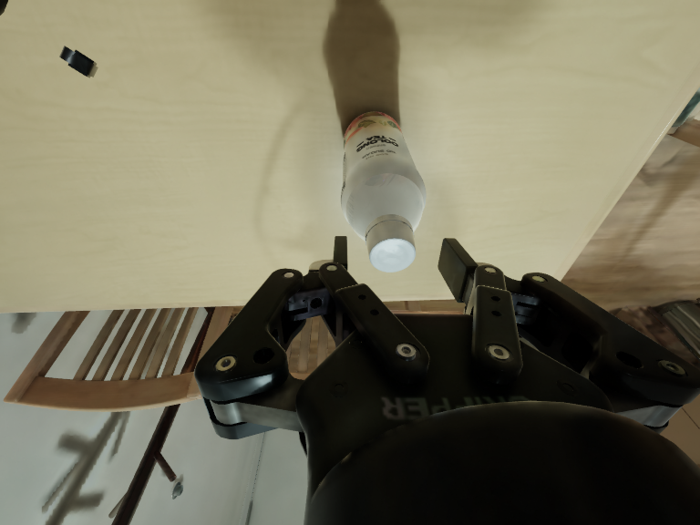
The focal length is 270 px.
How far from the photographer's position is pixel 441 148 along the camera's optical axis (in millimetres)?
326

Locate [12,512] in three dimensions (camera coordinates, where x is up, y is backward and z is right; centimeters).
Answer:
(-65.3, -70.0, -88.1)

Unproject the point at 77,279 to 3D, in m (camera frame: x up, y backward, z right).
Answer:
(-0.031, -0.486, -0.495)

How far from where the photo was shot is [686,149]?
1078mm

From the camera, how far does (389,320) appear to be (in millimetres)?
84

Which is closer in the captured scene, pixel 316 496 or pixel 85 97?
pixel 316 496

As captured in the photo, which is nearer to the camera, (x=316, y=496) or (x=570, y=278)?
(x=316, y=496)

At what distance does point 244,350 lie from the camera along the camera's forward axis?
7.7 cm

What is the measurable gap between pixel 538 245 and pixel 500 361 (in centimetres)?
45.0

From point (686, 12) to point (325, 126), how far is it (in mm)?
347

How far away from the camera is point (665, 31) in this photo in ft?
0.829

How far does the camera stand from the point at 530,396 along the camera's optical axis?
0.069 metres

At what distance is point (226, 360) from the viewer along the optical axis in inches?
2.92

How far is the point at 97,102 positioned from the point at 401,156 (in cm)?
33.9

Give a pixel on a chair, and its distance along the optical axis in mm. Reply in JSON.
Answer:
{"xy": [66, 397], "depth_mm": 639}

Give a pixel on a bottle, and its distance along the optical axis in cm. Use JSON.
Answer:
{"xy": [374, 189], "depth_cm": 18.3}

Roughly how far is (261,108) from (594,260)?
1897 mm

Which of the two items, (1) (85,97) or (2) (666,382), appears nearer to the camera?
(2) (666,382)

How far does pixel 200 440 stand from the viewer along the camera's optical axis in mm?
1472
